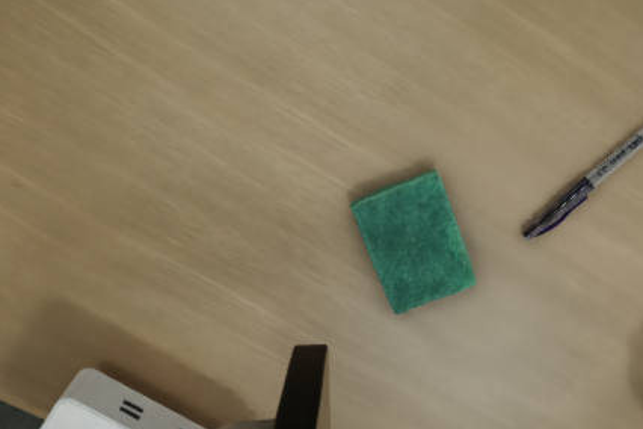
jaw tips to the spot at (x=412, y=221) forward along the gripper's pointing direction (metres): 0.317
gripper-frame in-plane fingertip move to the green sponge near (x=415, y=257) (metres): left 0.007, down 0.082
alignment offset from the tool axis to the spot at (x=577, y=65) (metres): right 0.099, up 0.039
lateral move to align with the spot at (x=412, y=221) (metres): left 0.009
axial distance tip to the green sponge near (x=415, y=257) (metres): 0.314
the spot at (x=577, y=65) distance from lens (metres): 0.495
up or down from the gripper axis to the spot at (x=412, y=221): down
